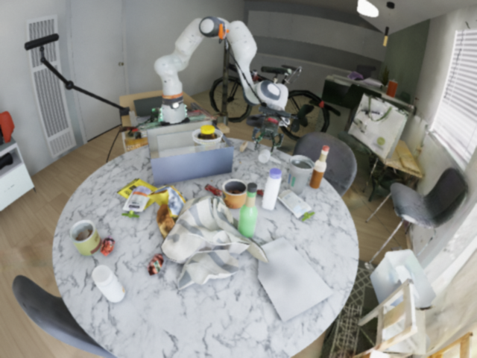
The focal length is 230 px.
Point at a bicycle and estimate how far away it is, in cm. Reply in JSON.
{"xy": [302, 119], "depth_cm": 269.9}
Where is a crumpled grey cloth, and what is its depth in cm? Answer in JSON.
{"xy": [192, 239], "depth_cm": 54.0}
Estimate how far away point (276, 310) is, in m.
0.442
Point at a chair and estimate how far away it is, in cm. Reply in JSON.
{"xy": [413, 205], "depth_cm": 125.7}
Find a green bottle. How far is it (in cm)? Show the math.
Location: (250, 210)
Endpoints: (239, 212), (257, 215)
Size in the image = √((257 − 239)² + (215 − 212)²) = 18 px
Real size ≈ 4.7 cm
Depth = focal length × real size / size in the image = 230 × 4.7 / 18 = 60.1 cm
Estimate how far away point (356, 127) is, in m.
1.919
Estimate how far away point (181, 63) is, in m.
1.077
